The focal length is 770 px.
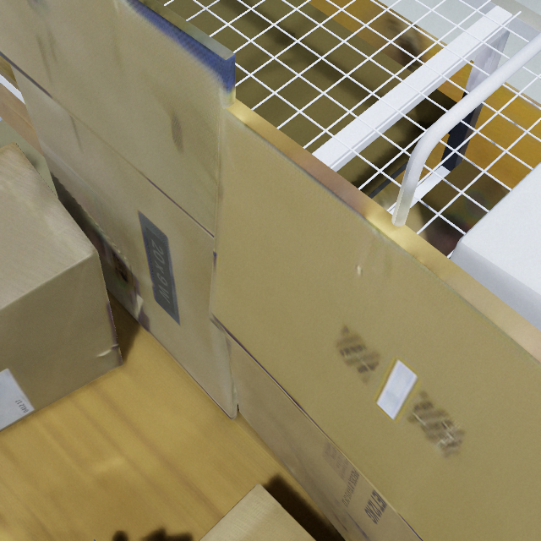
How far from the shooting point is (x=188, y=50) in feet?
2.256

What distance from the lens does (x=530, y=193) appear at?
676 millimetres

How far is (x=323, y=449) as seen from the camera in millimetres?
1017

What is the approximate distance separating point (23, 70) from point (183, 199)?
0.323m

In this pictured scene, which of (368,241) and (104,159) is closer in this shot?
(368,241)

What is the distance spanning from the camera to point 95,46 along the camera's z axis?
2.710 feet

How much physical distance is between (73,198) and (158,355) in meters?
0.324

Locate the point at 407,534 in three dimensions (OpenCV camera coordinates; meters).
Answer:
(0.160, 0.310, 0.902)

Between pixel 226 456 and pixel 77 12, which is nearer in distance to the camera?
pixel 77 12

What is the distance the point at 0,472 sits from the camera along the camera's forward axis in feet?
4.250

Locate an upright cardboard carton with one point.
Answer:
(318, 297)

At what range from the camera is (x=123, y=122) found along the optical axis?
89.4 centimetres

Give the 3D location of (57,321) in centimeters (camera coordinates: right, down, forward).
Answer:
(-32.9, 7.9, 118.4)

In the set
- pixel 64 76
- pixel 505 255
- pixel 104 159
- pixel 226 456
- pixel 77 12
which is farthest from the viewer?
pixel 226 456

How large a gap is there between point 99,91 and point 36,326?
1.397 ft

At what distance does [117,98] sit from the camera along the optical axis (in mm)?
864

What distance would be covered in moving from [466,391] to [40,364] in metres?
0.787

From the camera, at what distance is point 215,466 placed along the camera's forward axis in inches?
51.47
